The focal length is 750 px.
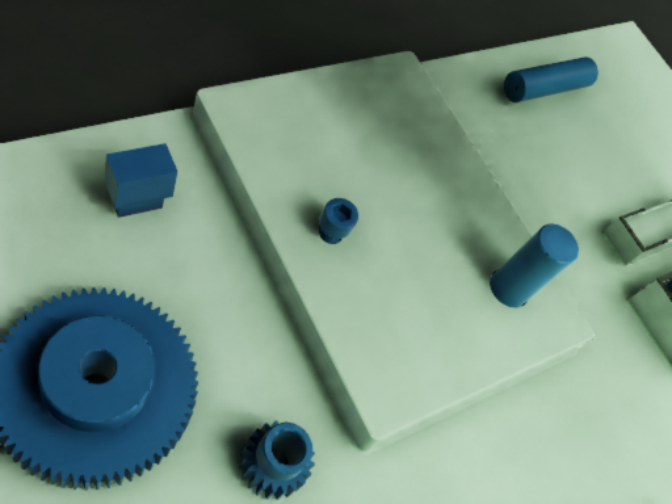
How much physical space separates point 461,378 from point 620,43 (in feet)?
0.808

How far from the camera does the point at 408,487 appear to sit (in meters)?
0.253

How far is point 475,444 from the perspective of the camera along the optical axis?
268 millimetres

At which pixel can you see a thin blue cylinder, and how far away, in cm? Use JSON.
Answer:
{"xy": [576, 75], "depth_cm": 36.7}

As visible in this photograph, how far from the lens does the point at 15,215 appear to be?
258mm

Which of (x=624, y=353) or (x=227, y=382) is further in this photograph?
(x=624, y=353)

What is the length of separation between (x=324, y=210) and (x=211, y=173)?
0.054 metres

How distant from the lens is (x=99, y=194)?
272 millimetres

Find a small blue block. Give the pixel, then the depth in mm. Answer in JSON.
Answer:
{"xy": [129, 175], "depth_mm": 250}

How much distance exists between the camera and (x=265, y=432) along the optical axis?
0.237 m

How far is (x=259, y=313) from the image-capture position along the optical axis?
0.880 ft

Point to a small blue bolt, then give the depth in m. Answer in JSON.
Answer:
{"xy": [337, 221], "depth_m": 0.263}

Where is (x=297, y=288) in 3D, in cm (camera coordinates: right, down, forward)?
(-1.3, 1.3, 26.2)

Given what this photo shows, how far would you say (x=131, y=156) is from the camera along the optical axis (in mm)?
254

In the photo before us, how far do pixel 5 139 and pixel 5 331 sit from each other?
0.082 metres

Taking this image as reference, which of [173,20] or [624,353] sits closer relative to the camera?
[624,353]

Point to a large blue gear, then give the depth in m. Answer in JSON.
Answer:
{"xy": [95, 420], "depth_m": 0.214}

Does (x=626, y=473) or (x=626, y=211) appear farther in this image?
(x=626, y=211)

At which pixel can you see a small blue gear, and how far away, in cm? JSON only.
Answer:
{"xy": [259, 456], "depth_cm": 22.9}

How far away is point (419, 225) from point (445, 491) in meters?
0.099

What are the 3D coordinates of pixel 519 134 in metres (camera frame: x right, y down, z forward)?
(0.086, -0.055, 0.354)

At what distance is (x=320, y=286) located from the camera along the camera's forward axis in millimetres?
265
